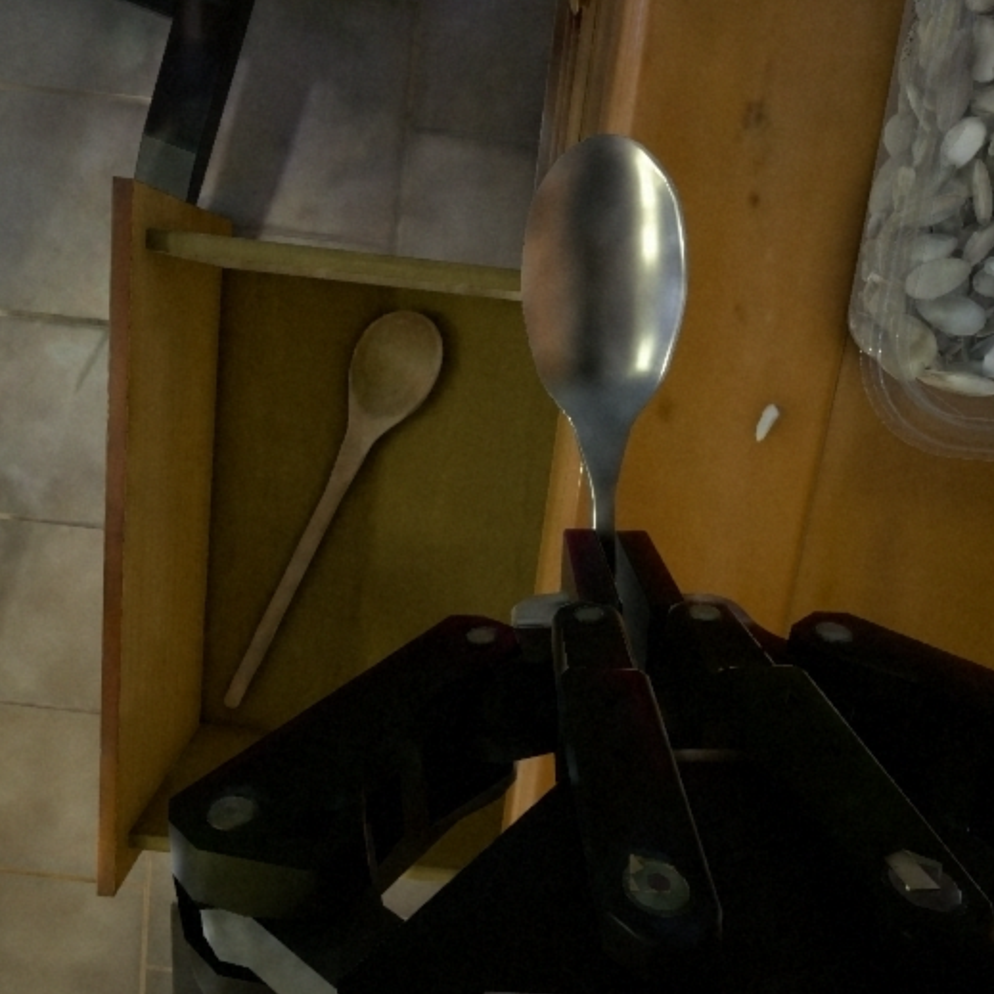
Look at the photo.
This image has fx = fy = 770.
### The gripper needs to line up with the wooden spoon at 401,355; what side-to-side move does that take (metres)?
0.074 m to the left.

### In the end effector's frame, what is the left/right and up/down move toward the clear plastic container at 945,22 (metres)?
0.078 m to the right, 0.116 m up.

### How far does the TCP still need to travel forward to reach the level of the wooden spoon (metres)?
Roughly 0.346 m.

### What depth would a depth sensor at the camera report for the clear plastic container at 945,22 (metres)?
Roughly 0.176 m.

